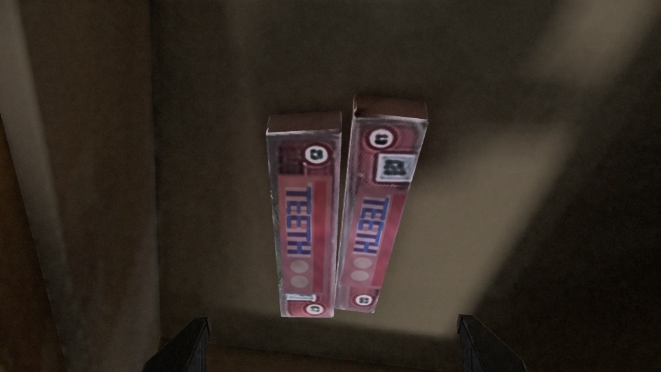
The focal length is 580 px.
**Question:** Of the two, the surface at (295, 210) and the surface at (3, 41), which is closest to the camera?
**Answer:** The surface at (3, 41).

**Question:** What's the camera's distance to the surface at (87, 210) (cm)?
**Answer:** 10.8 cm.

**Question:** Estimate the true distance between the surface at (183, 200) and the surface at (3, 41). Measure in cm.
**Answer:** 10.7 cm.

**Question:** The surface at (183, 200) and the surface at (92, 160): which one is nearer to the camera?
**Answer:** The surface at (92, 160).

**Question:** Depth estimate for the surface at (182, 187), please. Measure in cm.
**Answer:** 17.3 cm.

